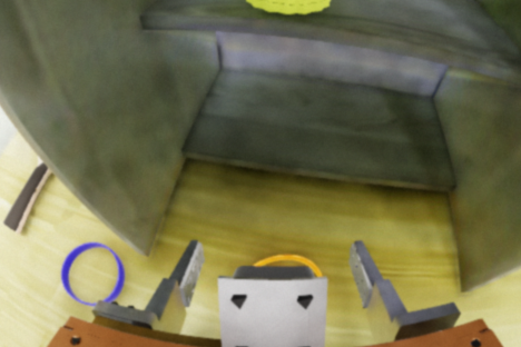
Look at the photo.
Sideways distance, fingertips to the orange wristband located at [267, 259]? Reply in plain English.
0.8 cm to the left, roughly.
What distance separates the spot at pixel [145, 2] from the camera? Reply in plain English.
Close to 17.3 cm.
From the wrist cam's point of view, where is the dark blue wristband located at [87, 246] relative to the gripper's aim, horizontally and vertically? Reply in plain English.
I'd say 18.5 cm to the left and 5.5 cm down.
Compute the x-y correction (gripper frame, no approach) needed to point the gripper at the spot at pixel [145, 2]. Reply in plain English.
To center the spot at pixel [145, 2] on the tool axis, the gripper moves 9.4 cm to the left and 15.3 cm up.
